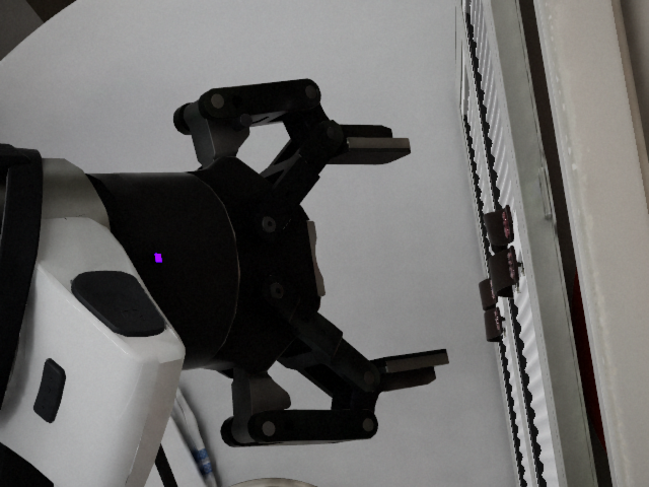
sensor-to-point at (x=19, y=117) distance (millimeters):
1295
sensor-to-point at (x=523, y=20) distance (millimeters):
707
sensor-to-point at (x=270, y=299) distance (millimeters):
509
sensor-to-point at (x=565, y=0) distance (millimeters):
414
